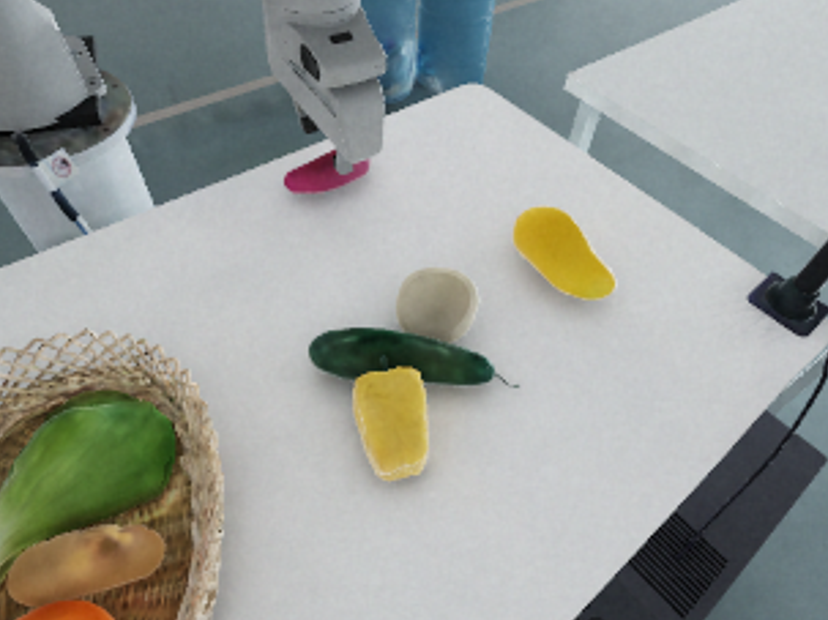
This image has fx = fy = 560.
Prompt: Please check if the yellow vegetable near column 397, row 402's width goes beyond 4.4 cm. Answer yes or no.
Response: Yes.

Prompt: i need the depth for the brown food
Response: Somewhere near 34.3 cm.

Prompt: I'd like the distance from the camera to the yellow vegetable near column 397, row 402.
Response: Roughly 45.8 cm from the viewpoint.

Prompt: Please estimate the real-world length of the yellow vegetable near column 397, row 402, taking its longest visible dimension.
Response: About 10.3 cm, I think.

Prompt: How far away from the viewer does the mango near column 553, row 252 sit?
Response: That's 58.2 cm.

